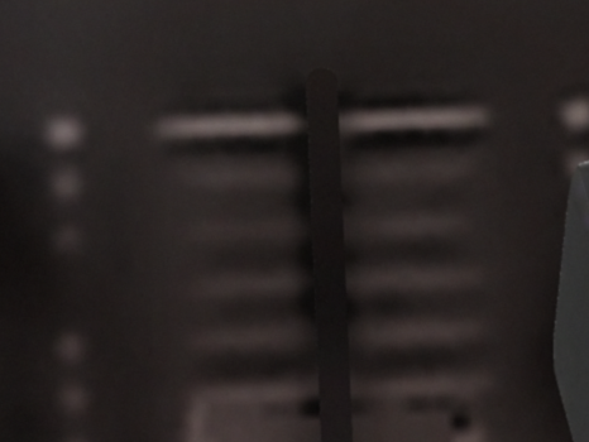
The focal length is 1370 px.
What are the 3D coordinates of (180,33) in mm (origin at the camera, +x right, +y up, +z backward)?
(-10, 16, -114)

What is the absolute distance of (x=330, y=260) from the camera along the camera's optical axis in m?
0.11

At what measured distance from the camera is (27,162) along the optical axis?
0.11m

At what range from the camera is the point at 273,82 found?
0.12 meters

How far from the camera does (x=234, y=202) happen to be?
0.374ft

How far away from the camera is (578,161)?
0.383 feet

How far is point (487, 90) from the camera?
0.12 m

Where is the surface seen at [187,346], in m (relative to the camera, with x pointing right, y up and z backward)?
(-0.009, -0.010, -0.113)

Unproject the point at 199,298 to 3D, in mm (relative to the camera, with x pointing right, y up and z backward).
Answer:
(-8, -6, -113)

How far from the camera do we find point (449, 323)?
4.53 inches

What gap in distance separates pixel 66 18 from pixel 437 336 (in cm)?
4.1

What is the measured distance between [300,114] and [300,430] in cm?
2.6

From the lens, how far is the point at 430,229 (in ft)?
0.38

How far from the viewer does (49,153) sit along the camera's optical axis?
113mm

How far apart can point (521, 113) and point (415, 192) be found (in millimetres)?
11
